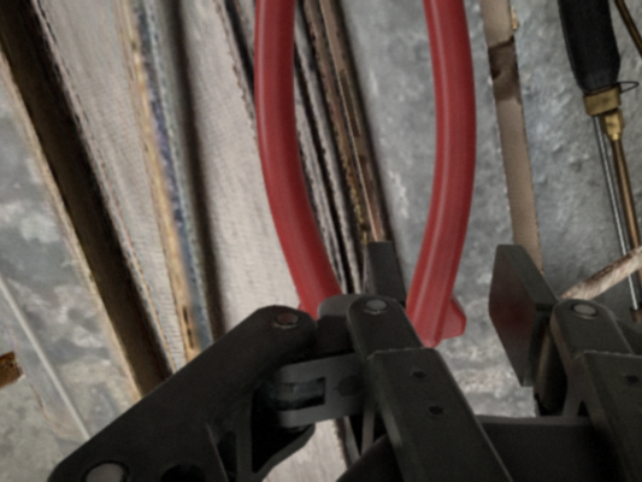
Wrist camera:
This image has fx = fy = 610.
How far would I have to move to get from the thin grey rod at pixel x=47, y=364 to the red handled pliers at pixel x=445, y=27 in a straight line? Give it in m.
0.174m
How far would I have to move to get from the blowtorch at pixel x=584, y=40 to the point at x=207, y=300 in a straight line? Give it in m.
0.620m
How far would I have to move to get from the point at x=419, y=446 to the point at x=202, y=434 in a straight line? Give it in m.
0.031m
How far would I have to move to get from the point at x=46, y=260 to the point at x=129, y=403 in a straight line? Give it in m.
0.061m
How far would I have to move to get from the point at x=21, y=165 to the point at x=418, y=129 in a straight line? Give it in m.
0.126m
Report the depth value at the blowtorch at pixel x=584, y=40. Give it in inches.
26.4in
